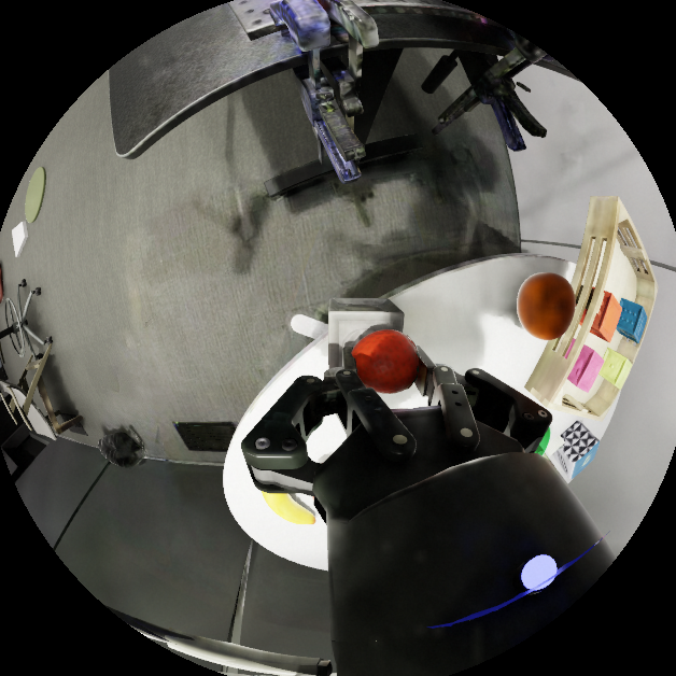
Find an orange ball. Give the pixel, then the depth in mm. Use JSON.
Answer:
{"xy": [534, 306], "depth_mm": 175}

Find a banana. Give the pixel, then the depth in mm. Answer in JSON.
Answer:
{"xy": [286, 502], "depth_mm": 289}

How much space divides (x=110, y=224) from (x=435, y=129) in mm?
1442

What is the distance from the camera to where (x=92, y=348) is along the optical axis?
1002 millimetres

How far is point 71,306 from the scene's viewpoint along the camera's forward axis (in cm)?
89.4

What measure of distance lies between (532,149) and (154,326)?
190.7cm

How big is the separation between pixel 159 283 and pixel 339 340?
1129 mm

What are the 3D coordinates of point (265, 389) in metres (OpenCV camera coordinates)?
(-0.080, 0.056, 0.258)

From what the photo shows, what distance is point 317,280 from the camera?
0.935 metres

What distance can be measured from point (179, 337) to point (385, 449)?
1.210 m

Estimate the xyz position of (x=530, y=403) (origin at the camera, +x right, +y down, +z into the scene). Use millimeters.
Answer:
(94, 32, 90)

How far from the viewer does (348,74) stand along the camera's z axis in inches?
4.92

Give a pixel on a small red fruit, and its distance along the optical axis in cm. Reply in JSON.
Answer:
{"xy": [379, 356], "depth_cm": 14.1}

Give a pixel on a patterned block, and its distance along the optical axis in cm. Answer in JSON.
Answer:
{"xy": [575, 456], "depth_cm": 26.4}

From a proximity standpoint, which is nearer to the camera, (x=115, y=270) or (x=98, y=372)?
(x=115, y=270)

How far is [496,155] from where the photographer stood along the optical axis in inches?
28.58

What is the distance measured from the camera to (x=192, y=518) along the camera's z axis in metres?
0.893

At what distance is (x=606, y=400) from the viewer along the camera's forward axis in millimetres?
257

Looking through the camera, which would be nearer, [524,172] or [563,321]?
[563,321]

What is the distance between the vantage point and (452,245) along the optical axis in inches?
35.06

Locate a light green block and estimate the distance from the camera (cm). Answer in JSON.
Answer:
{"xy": [613, 371], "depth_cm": 22.8}

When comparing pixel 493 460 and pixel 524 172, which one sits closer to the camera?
pixel 493 460
